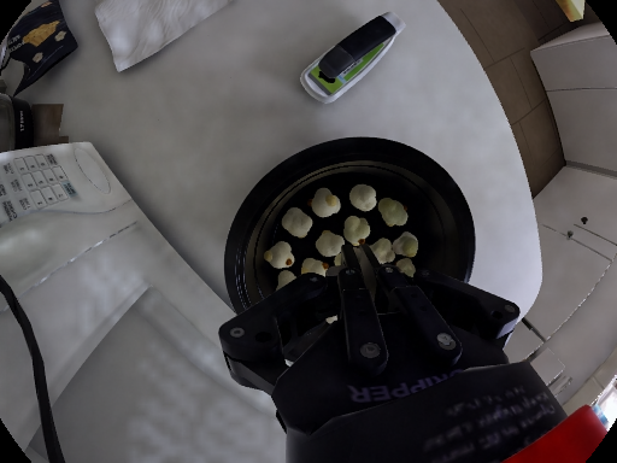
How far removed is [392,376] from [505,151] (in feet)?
1.00

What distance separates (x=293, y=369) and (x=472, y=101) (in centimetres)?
29.8

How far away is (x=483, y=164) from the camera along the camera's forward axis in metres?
0.23

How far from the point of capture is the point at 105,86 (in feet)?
0.61

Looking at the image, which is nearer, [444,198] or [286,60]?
[444,198]

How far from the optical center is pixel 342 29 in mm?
184

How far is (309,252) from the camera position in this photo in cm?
20.2

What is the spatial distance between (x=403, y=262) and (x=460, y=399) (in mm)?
175

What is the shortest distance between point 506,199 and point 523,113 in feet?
4.04

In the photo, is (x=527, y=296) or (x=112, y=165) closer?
(x=112, y=165)

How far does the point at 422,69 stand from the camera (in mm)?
197

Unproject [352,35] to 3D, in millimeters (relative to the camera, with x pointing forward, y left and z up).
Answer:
(135, -31, 138)

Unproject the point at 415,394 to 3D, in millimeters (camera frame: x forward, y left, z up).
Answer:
(34, -18, -28)

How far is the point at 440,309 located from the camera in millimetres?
115

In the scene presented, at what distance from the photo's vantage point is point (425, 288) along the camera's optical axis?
0.369 ft

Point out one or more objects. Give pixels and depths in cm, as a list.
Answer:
- popcorn (358, 228): 17.8 cm

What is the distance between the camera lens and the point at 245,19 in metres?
0.18
